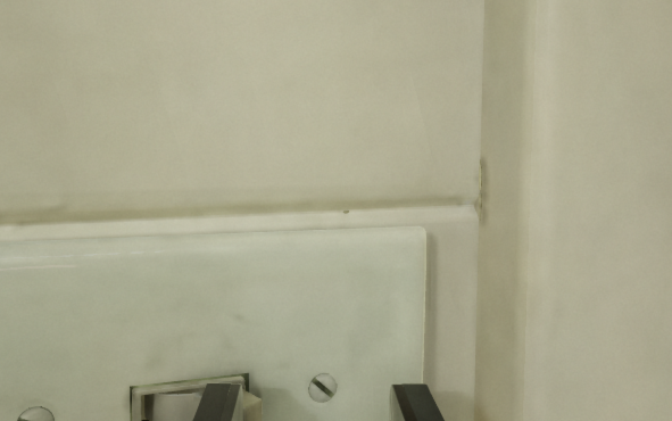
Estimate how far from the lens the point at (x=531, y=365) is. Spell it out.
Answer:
Fourteen centimetres.
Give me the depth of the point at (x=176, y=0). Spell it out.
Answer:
Twelve centimetres.
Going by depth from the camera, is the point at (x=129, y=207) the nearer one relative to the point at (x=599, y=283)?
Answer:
Yes.
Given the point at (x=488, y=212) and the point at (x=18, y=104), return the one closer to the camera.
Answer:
The point at (x=18, y=104).
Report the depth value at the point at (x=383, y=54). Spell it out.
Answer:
Fourteen centimetres.
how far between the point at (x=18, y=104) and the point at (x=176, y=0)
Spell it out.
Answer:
Four centimetres.
